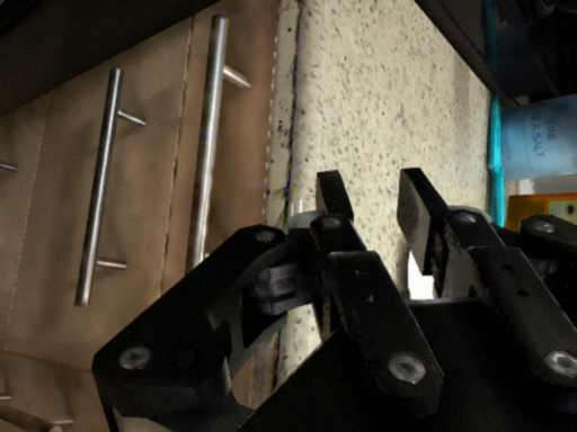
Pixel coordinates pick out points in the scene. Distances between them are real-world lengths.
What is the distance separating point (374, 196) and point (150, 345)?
24.1 cm

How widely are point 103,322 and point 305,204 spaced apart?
0.830ft

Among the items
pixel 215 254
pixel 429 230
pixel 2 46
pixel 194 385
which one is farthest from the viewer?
pixel 2 46

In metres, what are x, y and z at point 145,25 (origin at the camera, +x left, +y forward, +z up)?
(0.135, 0.451, 0.180)

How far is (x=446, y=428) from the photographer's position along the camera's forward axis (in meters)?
0.07

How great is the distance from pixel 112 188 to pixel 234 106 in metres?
0.17

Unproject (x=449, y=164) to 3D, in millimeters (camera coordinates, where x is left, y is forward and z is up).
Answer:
(-140, 417, 45)

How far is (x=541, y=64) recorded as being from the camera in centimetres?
48.2

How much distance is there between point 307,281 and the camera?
5.18 inches

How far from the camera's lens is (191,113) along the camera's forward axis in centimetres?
39.6

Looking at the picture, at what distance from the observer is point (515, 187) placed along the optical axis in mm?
578

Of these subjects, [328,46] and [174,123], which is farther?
[174,123]

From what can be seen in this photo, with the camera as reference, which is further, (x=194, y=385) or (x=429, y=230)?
(x=429, y=230)

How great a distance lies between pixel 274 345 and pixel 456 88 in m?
0.33

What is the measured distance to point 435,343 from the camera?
0.297ft

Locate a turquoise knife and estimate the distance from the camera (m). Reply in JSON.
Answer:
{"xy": [494, 209], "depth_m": 0.478}

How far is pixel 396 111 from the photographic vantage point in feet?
1.14

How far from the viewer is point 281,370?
0.780 ft
